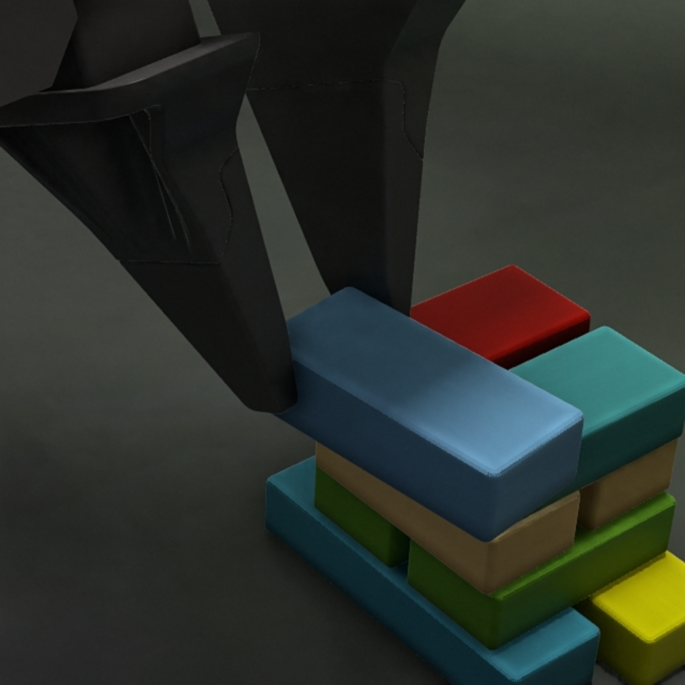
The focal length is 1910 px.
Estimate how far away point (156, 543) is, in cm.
44.9
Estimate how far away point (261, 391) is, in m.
0.337
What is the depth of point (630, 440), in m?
0.398
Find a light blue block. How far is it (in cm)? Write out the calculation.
Position in the image: (354, 387)
Edges: (385, 483), (460, 345)
Size in pixels = √((460 − 385)² + (483 − 345)²) = 157 px
True size ≈ 2.9 cm
Depth = focal length × true size / size in pixels = 1910 × 2.9 / 157 = 35.3 cm
